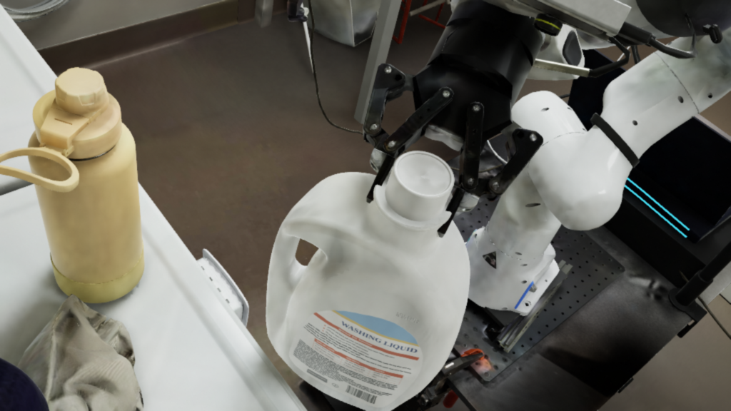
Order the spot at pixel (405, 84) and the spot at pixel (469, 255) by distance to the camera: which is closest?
It's the spot at pixel (405, 84).
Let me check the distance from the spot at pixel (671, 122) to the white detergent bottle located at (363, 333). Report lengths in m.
Looks like 0.628 meters.
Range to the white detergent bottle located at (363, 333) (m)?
It's about 0.562 meters away.
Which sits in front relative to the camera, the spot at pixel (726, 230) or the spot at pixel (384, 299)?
The nearer one is the spot at pixel (384, 299).
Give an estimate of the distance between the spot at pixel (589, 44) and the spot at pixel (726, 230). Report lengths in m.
I get 1.023 meters.
